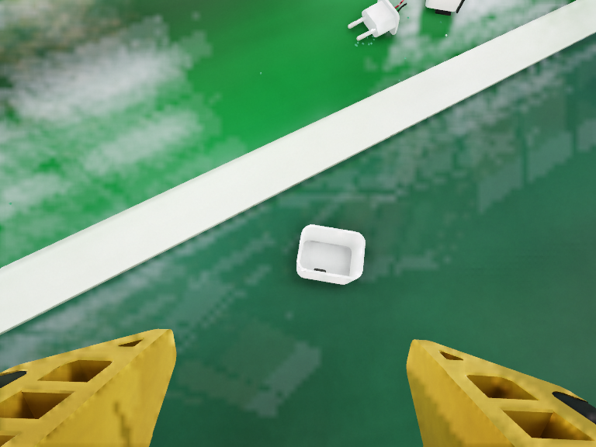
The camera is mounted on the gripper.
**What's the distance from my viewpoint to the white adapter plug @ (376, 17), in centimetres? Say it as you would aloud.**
Twenty-six centimetres

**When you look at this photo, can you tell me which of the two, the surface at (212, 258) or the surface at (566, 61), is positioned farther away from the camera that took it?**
The surface at (566, 61)

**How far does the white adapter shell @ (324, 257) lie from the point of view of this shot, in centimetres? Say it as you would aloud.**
Nineteen centimetres

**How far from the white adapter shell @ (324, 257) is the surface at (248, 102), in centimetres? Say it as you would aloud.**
Fifteen centimetres

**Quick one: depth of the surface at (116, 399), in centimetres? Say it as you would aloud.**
Six centimetres

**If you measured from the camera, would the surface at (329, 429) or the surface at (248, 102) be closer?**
The surface at (329, 429)

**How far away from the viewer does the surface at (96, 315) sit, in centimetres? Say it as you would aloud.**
Eighteen centimetres

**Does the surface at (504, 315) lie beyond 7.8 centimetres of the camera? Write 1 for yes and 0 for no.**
1

